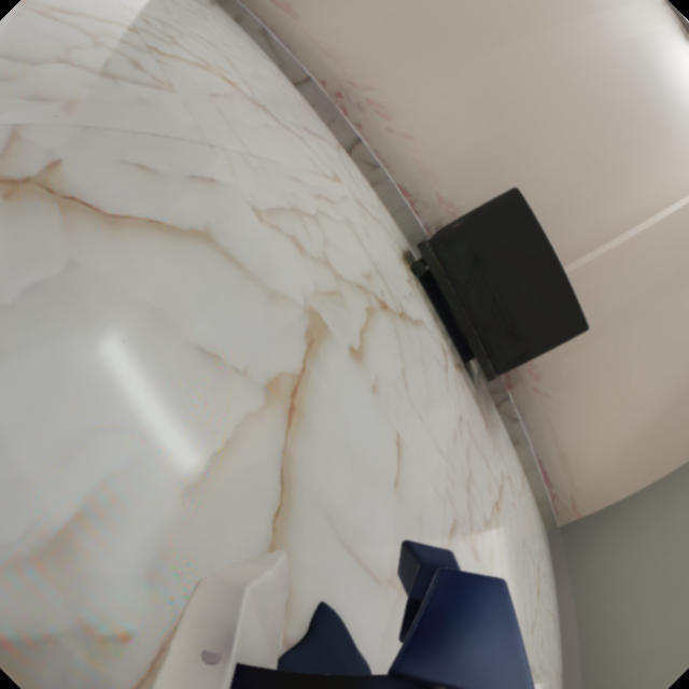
In camera coordinates, the surface at (382, 124) has a depth of 125 centimeters.
Measured from the camera, the farther of the surface at (279, 214) and the surface at (409, 95) is the surface at (409, 95).
Going straight from the surface at (382, 124) to the surface at (564, 303) covers 109 centimeters.
Subtracting the depth of the surface at (281, 324) from that of the surface at (348, 345) gives 10 centimeters.
The distance from the camera to the surface at (650, 324) is 113 centimeters.
The real-world distance between the surface at (279, 214) and the surface at (281, 324) is approximately 19 centimeters.
